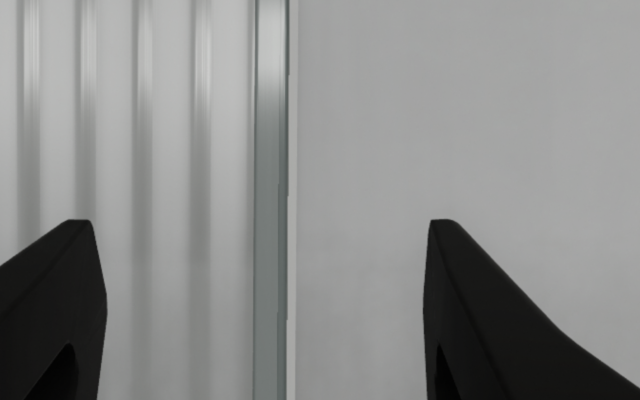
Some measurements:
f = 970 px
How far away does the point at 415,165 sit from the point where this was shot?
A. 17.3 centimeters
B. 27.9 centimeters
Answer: A
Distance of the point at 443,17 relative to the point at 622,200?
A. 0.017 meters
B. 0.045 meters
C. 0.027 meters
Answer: B
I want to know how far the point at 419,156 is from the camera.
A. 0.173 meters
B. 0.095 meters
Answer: A
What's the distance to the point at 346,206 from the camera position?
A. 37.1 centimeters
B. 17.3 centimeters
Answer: B
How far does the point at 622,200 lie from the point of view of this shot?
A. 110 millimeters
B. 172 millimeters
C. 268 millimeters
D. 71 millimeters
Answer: B
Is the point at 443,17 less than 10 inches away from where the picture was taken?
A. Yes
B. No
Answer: A
